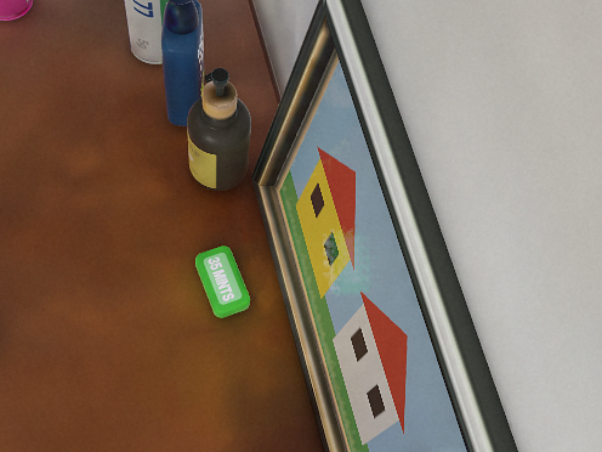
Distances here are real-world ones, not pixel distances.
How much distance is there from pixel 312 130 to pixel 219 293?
0.758 ft

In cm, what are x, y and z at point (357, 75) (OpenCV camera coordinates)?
(4.8, -12.8, 71.2)

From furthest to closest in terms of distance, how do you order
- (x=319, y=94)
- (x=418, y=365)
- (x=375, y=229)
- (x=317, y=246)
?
(x=317, y=246) > (x=319, y=94) > (x=375, y=229) > (x=418, y=365)

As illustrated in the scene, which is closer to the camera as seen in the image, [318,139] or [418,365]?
[418,365]

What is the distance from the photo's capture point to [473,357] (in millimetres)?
616

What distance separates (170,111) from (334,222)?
319 mm

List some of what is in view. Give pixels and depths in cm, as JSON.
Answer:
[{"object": "small green block", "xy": [222, 288], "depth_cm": 97.9}, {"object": "dark pump bottle", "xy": [219, 139], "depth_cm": 94.3}]

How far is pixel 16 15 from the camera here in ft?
3.69

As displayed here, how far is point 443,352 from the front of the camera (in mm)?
629

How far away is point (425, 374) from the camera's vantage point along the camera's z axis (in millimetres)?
699

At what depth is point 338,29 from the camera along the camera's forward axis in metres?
0.74

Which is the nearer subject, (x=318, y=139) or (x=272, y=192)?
(x=318, y=139)

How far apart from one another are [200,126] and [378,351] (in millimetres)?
335

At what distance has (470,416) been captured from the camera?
602mm

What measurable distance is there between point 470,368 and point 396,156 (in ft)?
0.59

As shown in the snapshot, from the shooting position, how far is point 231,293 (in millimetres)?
977

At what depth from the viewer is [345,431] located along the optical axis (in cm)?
89.6

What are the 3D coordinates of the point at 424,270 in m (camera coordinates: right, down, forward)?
(0.094, 0.034, 0.641)
